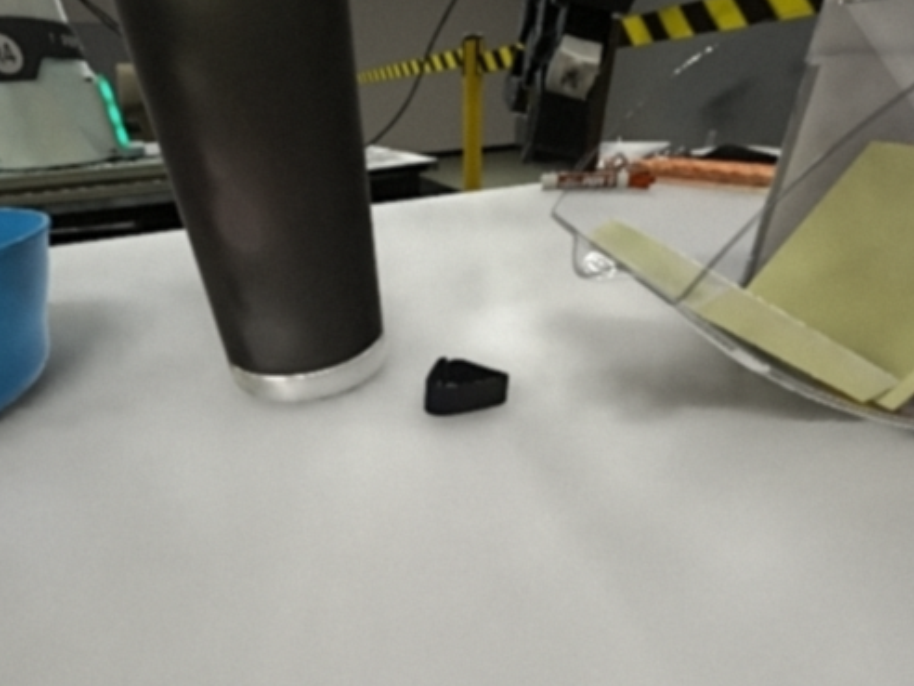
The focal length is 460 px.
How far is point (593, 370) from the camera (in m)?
0.200
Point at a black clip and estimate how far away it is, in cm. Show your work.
Pixel: (437, 402)
Endpoints: (425, 386), (509, 386)
Apparent span = 509 - 425 = 84 px
Real span ~ 3.2 cm
Depth = focal length * real span / apparent span = 460 * 3.2 / 84 = 17.5 cm
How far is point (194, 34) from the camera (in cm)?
12.4
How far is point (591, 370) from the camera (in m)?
0.200
